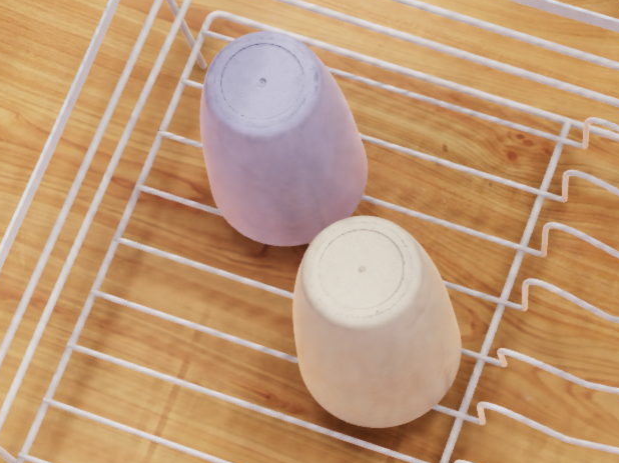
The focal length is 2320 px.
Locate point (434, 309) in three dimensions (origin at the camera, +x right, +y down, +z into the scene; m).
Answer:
(0.055, 0.035, 1.024)

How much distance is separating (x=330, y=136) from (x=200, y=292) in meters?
0.133

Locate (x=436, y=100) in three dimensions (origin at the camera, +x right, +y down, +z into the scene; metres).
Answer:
(0.063, -0.065, 1.150)

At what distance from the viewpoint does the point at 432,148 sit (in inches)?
46.18

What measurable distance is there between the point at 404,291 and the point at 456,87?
18.5cm

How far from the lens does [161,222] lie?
116.9cm

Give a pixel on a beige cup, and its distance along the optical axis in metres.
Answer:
(379, 374), 1.032 metres

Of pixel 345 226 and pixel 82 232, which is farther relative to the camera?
pixel 82 232

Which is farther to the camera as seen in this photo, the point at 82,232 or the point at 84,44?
the point at 84,44

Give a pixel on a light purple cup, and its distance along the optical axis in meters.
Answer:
[285,117], 1.037 meters

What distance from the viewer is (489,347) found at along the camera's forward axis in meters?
1.104

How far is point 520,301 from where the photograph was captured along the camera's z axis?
113.9 centimetres

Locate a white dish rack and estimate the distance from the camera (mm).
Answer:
[78,83], 1071 mm

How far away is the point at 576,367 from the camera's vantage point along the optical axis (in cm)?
112.4

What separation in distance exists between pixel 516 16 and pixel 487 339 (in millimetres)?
189

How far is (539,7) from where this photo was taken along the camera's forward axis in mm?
1075

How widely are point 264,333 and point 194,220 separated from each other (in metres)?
0.071

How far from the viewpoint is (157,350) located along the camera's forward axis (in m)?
1.143

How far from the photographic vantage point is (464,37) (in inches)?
47.04

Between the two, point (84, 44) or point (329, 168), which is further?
point (84, 44)
